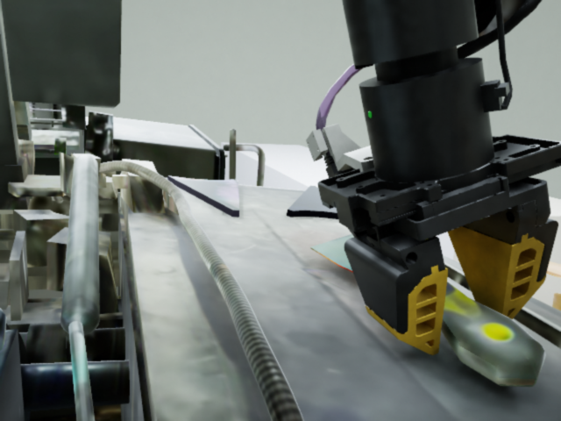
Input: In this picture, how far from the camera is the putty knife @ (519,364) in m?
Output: about 0.256 meters
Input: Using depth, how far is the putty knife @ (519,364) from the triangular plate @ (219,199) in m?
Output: about 0.362 meters
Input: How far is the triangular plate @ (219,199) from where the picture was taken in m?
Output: about 0.568 meters
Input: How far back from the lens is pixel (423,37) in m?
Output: about 0.239 meters
